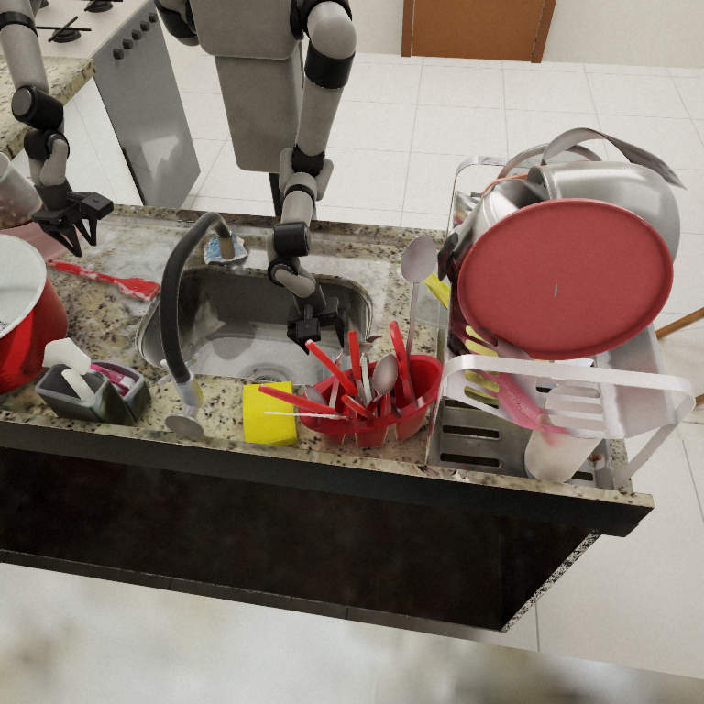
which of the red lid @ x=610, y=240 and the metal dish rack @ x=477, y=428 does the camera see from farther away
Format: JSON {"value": "metal dish rack"}
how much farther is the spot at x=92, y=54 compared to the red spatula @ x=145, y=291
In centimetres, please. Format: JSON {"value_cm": 69.0}
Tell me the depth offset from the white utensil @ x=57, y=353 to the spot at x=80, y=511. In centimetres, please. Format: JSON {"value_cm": 77.4}
